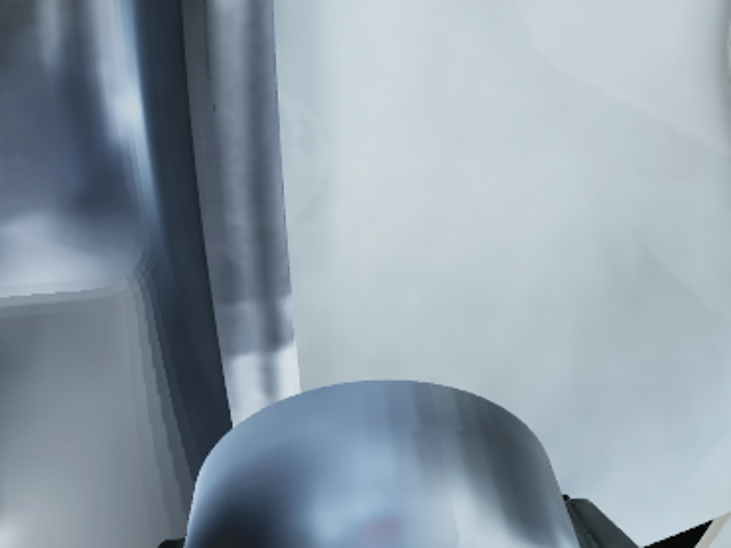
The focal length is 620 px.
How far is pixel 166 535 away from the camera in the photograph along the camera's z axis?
241mm

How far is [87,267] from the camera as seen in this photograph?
35.9cm

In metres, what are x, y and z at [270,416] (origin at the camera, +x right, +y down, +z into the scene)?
(-0.014, 0.021, 0.089)

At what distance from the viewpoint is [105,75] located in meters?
0.30

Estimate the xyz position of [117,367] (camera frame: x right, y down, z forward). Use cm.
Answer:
(-13.9, 5.0, 32.1)

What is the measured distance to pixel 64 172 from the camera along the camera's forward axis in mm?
326

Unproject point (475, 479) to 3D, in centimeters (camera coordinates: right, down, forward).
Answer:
(1.4, 2.6, 7.5)

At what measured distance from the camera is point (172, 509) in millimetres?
248

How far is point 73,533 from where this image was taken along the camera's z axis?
24.4cm

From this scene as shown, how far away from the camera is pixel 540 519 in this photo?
0.244 feet

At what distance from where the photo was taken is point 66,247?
349 mm

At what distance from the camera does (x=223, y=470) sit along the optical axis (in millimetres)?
86
